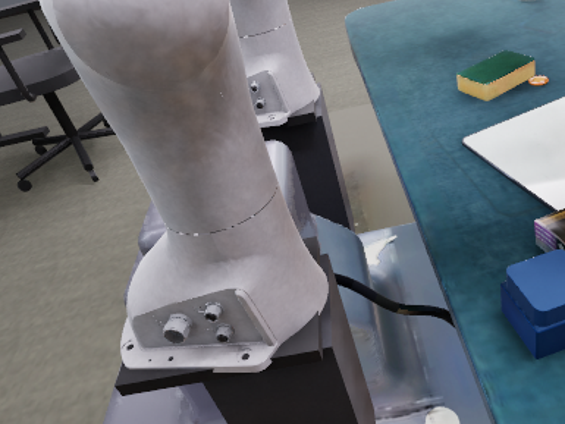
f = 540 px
Question: Tell me how far into the scene the blue block seen at column 545, row 289 sits, measured from the camera.
Answer: Roughly 431 millimetres

Question: Is the spot at column 195, row 141 less than 300 millimetres out from the lens?
Answer: No

Question: How much farther into the scene does the spot at column 294, row 291 lie than the spot at column 143, row 63?
Answer: Roughly 210 millimetres

